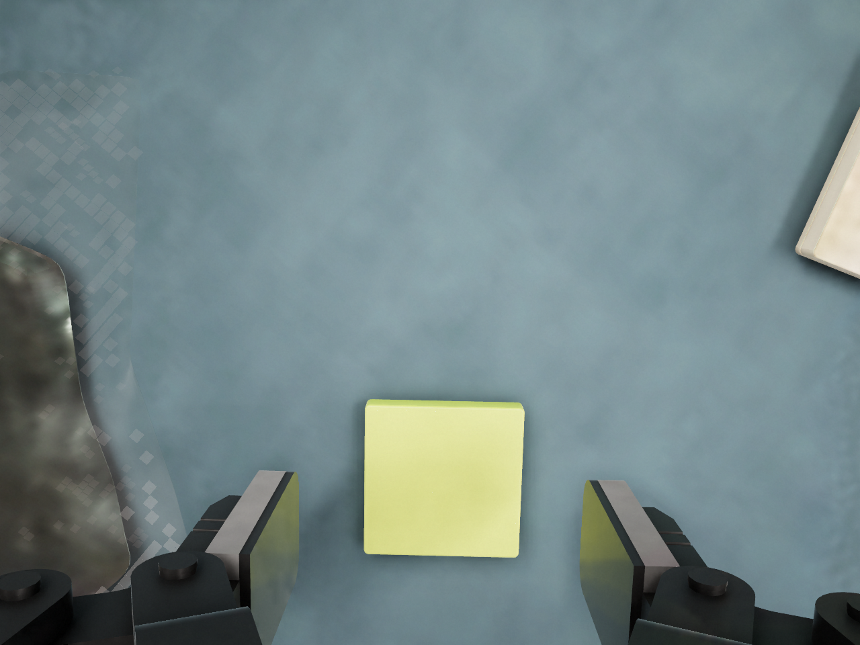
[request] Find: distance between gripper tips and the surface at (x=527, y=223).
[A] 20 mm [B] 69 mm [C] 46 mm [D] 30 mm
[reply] [B] 69 mm
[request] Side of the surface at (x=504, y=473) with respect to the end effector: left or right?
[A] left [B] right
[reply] [B] right
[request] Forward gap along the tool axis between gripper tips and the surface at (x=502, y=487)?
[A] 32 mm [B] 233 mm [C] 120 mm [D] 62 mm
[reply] [A] 32 mm
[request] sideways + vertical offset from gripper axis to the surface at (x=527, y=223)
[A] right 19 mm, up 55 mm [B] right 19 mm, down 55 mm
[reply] [A] right 19 mm, up 55 mm
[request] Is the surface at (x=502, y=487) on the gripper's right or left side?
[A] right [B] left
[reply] [A] right
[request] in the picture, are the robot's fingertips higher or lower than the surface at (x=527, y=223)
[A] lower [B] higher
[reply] [A] lower
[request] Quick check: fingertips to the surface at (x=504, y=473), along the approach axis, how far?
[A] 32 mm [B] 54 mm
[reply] [A] 32 mm
